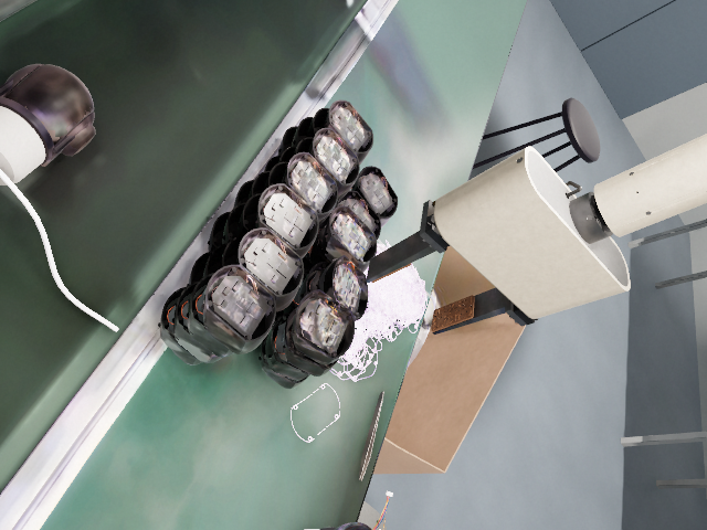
- To pick up the black cover at (337, 328), how wide is it across? No need to be exact.
- 3 inches
- Checking: how far is the black cover at (337, 328) from my camera right now? No need to be exact.
- 26 inches
